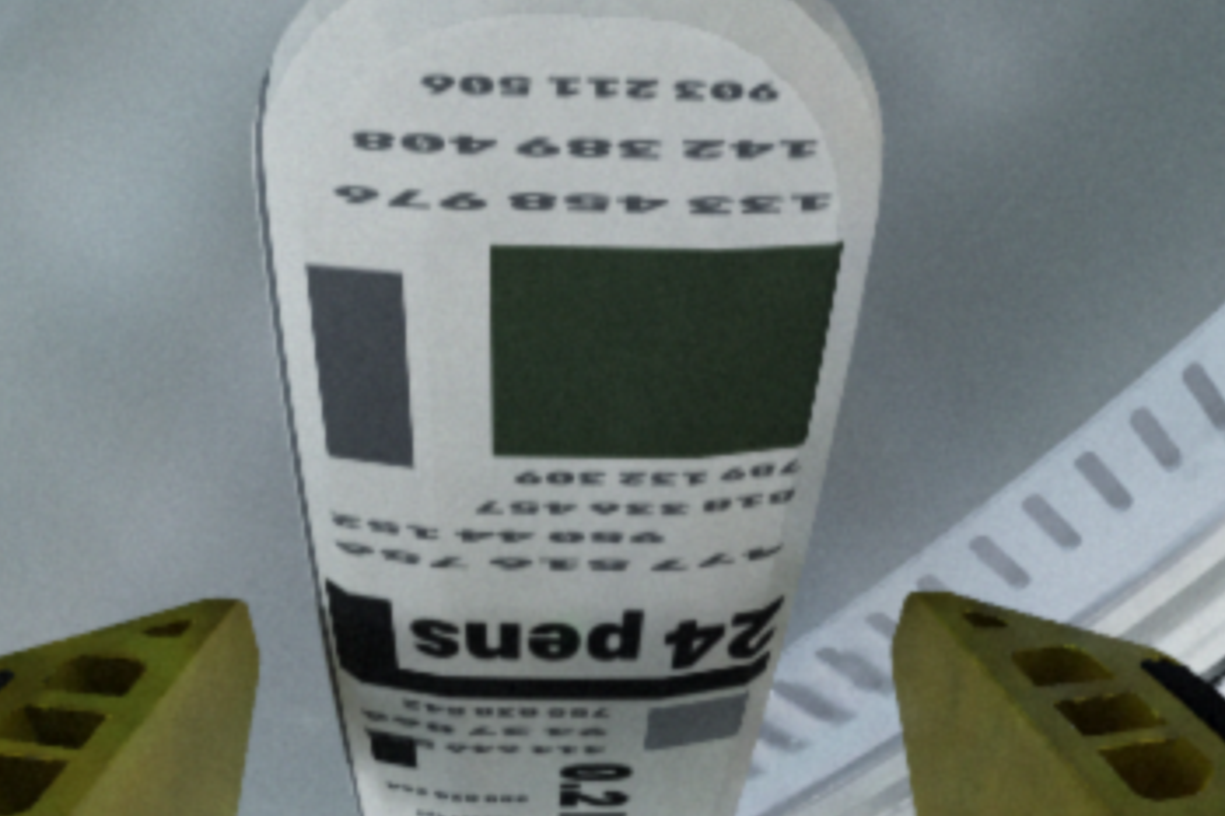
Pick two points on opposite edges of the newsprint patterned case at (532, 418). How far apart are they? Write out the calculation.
Actual span ≈ 5.7 cm
Edge pixels: (283, 418), (835, 418)
Span in pixels = 835 − 283 = 552 px
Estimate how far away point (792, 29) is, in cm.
8.4
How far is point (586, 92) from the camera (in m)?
0.084
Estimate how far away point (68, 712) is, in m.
0.100
